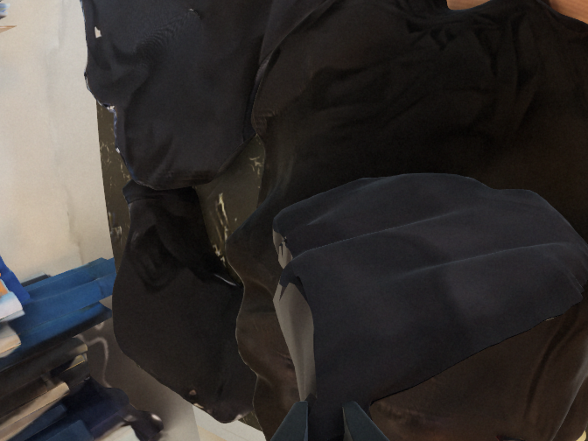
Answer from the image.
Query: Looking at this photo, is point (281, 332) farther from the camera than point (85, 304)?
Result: no
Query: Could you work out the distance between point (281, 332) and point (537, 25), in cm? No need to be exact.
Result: 40
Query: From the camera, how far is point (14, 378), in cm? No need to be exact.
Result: 108
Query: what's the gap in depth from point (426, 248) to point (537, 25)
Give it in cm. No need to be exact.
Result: 15
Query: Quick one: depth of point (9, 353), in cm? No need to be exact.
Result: 107
